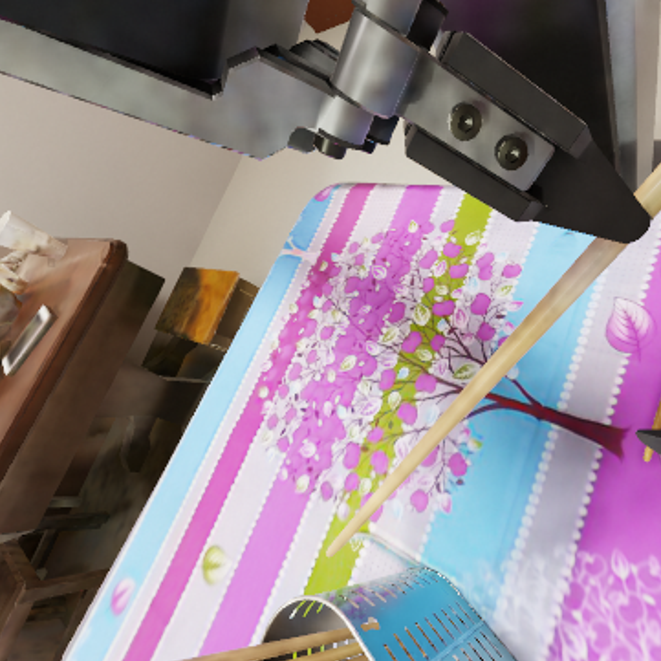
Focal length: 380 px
Between the tan wooden chopstick near x=605, y=255 and the surface at x=491, y=520, the distance is 284 mm.
The surface at x=597, y=616 lies at a distance from the surface at x=303, y=433 of about 325 mm.
The distance between the camera and the tan wooden chopstick near x=605, y=255 comes out to 80 mm.
From the camera, the surface at x=173, y=416 is more distant than the surface at x=30, y=337 by 462 mm.
As far as I can tell, the surface at x=597, y=616 is 221 mm from the camera.
Seen from the camera, the surface at x=334, y=411 lies at a depth of 442 mm.
The range from the camera to the surface at x=544, y=185 is 68 mm.
